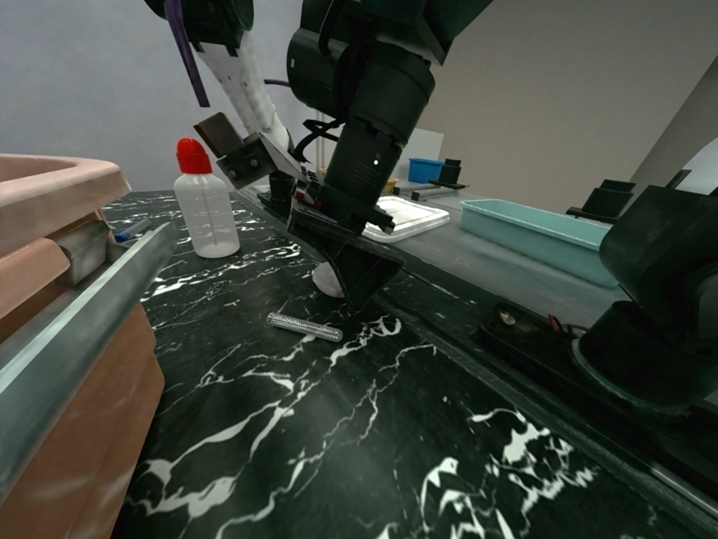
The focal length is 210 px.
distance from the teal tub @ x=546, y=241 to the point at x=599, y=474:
37.7 cm
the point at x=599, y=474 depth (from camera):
13.5 cm
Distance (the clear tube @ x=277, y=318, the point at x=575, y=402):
26.9 cm
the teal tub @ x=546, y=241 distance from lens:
39.7 cm
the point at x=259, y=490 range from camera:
11.5 cm
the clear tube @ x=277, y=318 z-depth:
20.7 cm
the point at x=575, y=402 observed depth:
17.6 cm
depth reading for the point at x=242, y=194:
65.9 cm
